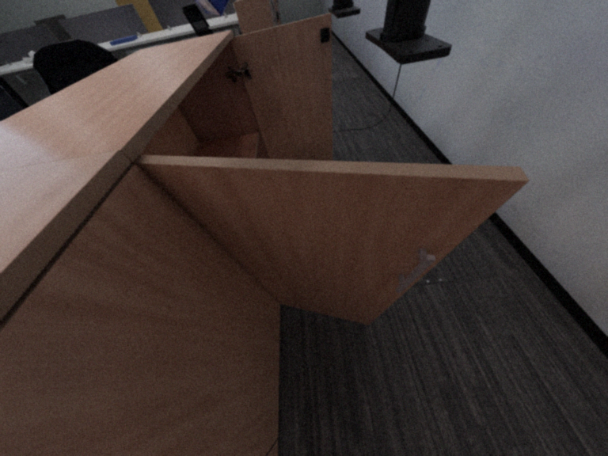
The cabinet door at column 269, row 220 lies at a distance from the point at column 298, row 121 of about 100.6 centimetres.
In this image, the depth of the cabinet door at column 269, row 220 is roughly 28.5 centimetres.
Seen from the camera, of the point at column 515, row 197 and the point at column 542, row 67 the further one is the point at column 515, row 197.
